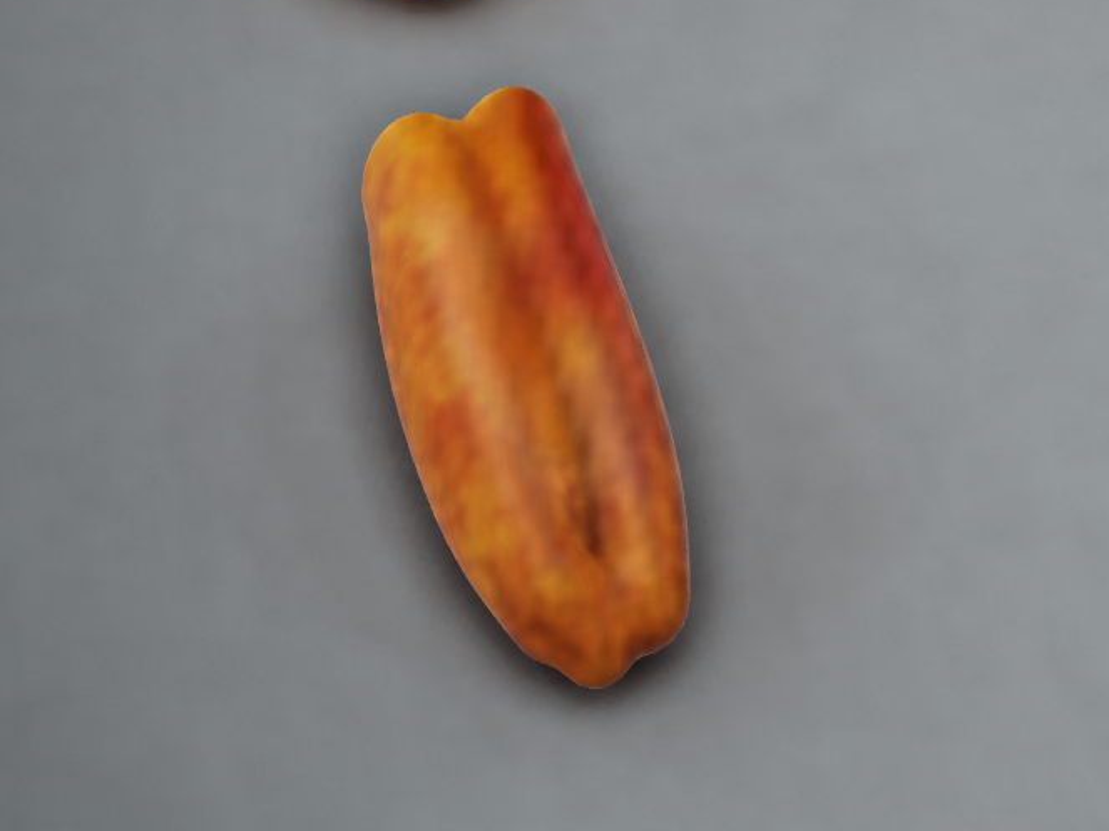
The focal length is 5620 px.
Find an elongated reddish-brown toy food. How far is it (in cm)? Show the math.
Location: (495, 186)
Opposite edges: (404, 435), (646, 354)
Apparent span = √((646 − 404)² + (435 − 354)²) = 255 px
Physical span ≈ 2.3 cm
Distance from the camera = focal length × physical span ÷ apparent span = 5620 × 2.3 ÷ 255 = 50.7 cm
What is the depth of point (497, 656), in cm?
51.4
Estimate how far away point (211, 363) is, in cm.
53.8
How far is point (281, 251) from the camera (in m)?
0.550
